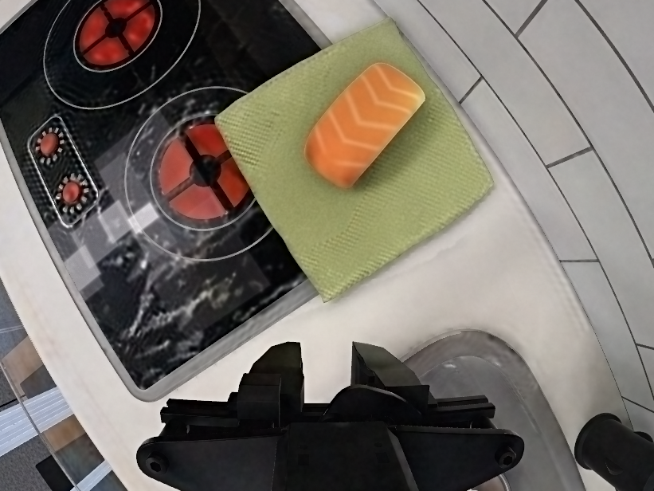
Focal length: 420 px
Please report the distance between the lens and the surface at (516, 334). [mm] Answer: Around 201 millimeters.
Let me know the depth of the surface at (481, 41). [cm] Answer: Around 15.4 centimeters.
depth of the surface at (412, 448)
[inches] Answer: Around 3.6 inches.
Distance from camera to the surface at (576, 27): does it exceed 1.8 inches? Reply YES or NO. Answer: YES.
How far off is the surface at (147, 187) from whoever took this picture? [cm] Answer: Around 20.0 centimeters.
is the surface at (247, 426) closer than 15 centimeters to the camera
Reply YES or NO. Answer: YES.
